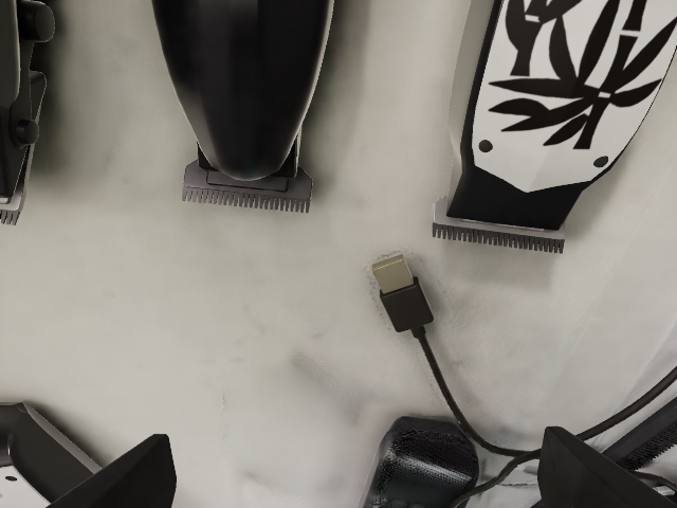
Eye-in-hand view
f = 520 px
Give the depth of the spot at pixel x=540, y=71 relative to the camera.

~11.8 cm

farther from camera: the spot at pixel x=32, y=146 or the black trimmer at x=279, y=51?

the spot at pixel x=32, y=146

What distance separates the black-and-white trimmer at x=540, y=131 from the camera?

~12.6 cm

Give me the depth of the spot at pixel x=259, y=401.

~23.4 cm

